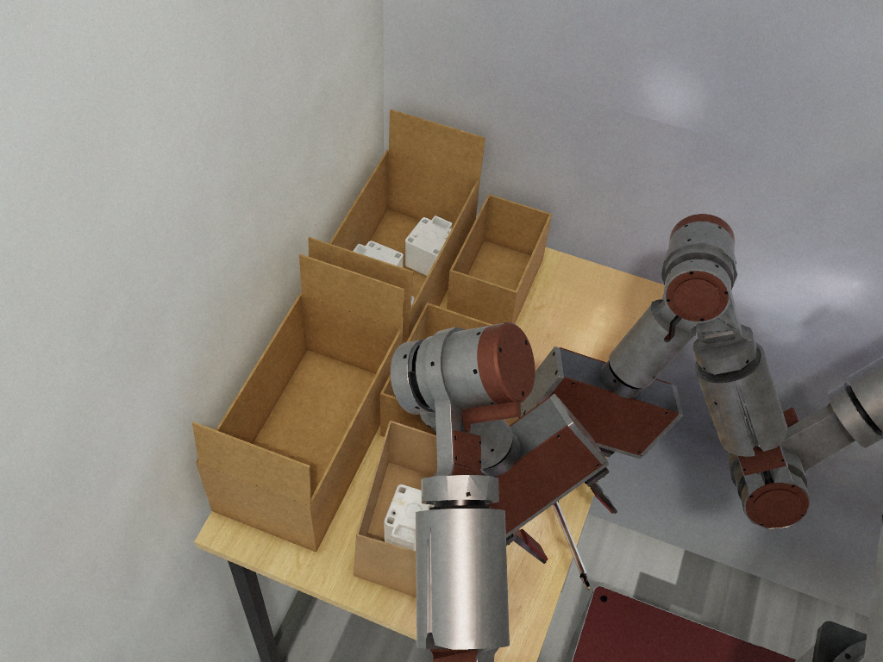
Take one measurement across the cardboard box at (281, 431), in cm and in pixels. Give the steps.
Real size ≈ 34.0 cm
Edges: (237, 521), (361, 274)
Size in the image = √((361 - 237)² + (521 - 274)²) = 276 px
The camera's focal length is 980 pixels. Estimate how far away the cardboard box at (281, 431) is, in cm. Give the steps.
Depth = focal length × real size / size in the image = 980 × 34.0 / 276 = 120.7 cm
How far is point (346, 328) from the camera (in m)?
1.300
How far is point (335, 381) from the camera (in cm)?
135.0
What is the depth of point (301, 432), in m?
1.301
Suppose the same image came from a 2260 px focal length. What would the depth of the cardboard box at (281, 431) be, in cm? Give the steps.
Depth = focal length × real size / size in the image = 2260 × 34.0 / 276 = 278.4 cm
